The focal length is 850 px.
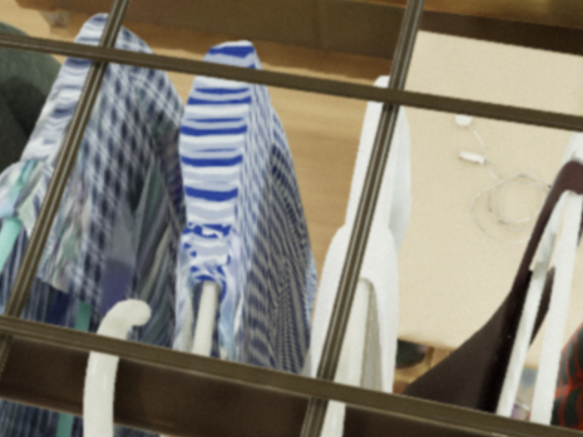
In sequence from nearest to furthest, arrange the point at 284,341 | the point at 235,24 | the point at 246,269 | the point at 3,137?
the point at 246,269
the point at 3,137
the point at 284,341
the point at 235,24

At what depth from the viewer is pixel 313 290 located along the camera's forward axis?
813 millimetres

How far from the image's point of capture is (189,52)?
76.55 inches

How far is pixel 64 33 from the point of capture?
199.5cm

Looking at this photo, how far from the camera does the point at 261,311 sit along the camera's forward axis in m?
0.436

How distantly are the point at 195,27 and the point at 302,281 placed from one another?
1.238 m

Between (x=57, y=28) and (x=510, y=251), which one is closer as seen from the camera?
(x=510, y=251)

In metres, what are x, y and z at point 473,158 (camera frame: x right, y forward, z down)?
(0.272, 1.281, -0.090)

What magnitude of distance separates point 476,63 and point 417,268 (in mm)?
351

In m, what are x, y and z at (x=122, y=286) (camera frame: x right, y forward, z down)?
(-0.093, 0.470, 0.037)

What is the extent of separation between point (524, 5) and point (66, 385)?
1415 mm

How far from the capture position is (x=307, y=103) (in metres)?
1.870

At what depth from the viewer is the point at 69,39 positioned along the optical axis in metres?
1.988

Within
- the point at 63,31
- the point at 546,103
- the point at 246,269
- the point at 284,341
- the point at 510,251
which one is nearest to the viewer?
the point at 246,269

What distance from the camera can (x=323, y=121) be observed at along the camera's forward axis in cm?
185.0

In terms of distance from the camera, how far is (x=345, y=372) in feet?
0.650

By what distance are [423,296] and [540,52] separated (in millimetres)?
439

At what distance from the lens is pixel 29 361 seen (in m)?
0.205

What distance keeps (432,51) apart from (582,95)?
0.786 ft

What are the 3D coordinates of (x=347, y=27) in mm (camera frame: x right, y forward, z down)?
(109, 1685, -374)

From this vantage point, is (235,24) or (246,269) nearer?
(246,269)

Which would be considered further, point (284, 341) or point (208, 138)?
point (284, 341)

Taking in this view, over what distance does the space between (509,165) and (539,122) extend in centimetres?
116.9
